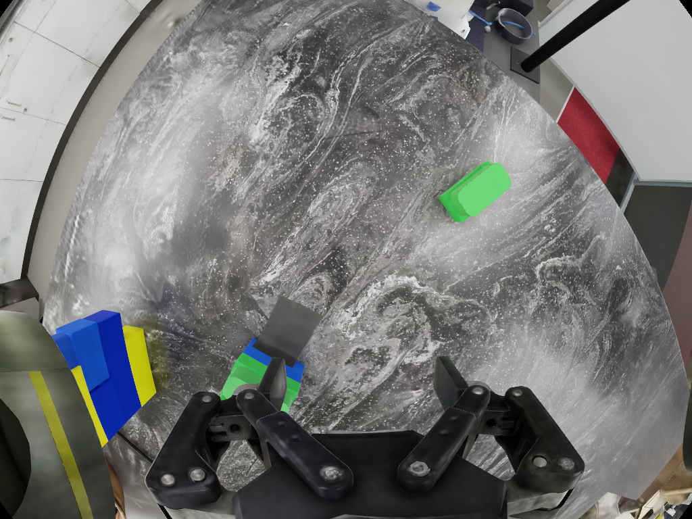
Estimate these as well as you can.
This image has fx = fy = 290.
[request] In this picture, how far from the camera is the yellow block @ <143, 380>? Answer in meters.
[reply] Estimated at 0.282 m.
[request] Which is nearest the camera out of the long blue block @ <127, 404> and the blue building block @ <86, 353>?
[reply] Should be the blue building block.
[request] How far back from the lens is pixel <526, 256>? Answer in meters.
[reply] Roughly 0.284 m.
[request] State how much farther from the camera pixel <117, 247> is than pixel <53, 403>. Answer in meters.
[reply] Roughly 0.272 m farther from the camera.
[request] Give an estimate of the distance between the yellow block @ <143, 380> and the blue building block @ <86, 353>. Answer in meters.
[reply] 0.109 m or so.
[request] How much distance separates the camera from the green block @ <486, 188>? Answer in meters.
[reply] Depth: 0.237 m.
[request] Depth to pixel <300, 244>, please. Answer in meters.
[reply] About 0.281 m.
